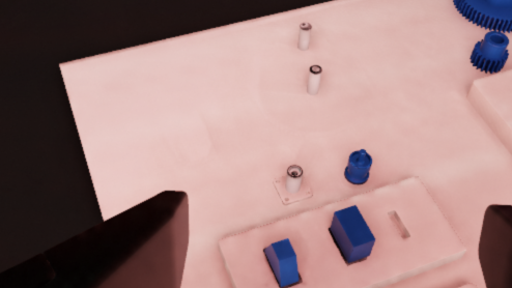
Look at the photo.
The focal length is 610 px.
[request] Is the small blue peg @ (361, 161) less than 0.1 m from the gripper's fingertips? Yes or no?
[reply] No
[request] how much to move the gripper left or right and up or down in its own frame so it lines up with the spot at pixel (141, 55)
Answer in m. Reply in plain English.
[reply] Aligning the claw with the spot at pixel (141, 55) in the gripper's frame takes 0.10 m to the left and 0.04 m down.
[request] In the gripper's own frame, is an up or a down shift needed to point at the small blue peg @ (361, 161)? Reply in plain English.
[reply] In the gripper's own frame, the vertical direction toward the small blue peg @ (361, 161) is down.
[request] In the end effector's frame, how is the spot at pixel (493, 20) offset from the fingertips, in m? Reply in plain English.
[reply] In the end effector's own frame, reaching the spot at pixel (493, 20) takes a move of 0.13 m to the right, 0.02 m down and 0.33 m forward.
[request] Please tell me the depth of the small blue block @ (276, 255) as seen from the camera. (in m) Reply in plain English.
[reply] From the lens, the small blue block @ (276, 255) is about 0.28 m away.
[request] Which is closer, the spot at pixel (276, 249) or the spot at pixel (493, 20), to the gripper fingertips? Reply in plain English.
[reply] Between the spot at pixel (276, 249) and the spot at pixel (493, 20), my fingertips are closest to the spot at pixel (276, 249).
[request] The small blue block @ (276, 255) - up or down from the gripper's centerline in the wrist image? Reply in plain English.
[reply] To line up on the small blue block @ (276, 255), the camera view shows the gripper should go down.
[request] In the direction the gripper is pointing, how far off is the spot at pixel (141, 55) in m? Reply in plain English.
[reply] For the fingertips to be even with the spot at pixel (141, 55), the arm must advance 0.29 m.
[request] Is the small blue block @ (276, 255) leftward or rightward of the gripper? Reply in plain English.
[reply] With respect to the fingers, the small blue block @ (276, 255) is located on the left.
